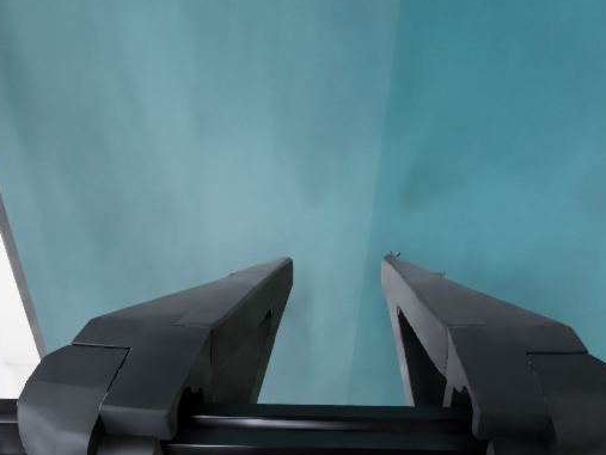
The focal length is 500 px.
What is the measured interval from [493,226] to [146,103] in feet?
0.44

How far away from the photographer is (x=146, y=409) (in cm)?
7.9

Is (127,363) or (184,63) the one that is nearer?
(127,363)

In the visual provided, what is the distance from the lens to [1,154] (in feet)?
0.61

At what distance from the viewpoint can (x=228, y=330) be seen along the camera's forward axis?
10.5cm

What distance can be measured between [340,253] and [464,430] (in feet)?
0.38

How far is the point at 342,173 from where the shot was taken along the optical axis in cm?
18.2

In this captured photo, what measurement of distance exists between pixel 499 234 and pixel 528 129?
4.2 centimetres

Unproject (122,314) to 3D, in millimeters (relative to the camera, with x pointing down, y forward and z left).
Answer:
(18, 102, 36)

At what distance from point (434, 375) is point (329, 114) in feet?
0.30

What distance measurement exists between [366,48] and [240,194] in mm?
68

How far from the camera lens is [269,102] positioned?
0.17 meters

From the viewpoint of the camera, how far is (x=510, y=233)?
19.0 centimetres

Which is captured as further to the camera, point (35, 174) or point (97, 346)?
point (35, 174)

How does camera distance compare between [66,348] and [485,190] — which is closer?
[66,348]

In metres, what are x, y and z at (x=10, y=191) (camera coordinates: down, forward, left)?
(-0.013, 0.194, 0.109)

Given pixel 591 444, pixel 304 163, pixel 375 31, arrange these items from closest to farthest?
pixel 591 444 → pixel 375 31 → pixel 304 163

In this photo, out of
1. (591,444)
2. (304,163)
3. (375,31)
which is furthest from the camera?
(304,163)

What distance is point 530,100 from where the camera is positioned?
0.543 ft

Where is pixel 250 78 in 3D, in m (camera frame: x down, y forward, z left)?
(-0.049, 0.168, 0.017)

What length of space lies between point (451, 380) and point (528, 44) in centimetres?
11.7

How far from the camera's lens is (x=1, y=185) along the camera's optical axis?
0.632 ft

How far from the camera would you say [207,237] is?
0.20m
